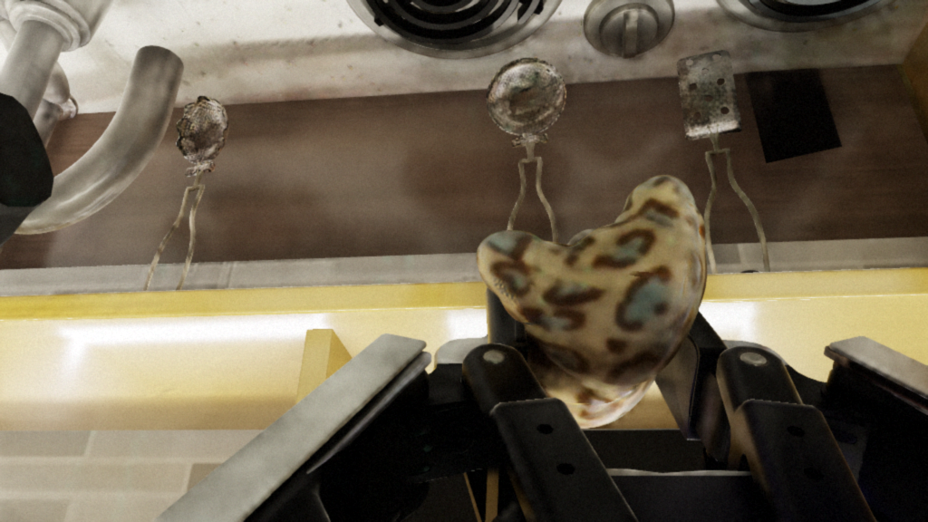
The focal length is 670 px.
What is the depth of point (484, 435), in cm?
12.4
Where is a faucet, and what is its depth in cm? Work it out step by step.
Pixel: (129, 151)
Edge pixels: (60, 229), (177, 56)
Size in the image = √((177 - 60)² + (229 - 56)²) = 209 px
Actual size ≈ 8.6 cm
Depth = focal length × actual size / size in the image = 670 × 8.6 / 209 = 27.6 cm
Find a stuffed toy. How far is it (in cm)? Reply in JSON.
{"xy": [619, 285], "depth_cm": 12.5}
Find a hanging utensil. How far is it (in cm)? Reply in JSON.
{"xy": [519, 91], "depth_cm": 37.5}
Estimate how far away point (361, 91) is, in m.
0.467
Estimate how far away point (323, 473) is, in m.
0.094
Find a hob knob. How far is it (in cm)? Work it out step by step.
Pixel: (639, 25)
Edge pixels: (607, 50), (650, 7)
Size in the image = √((650 - 607)² + (50 - 7)²) = 61 px
Actual size ≈ 3.5 cm
Depth = focal length × actual size / size in the image = 670 × 3.5 / 61 = 38.4 cm
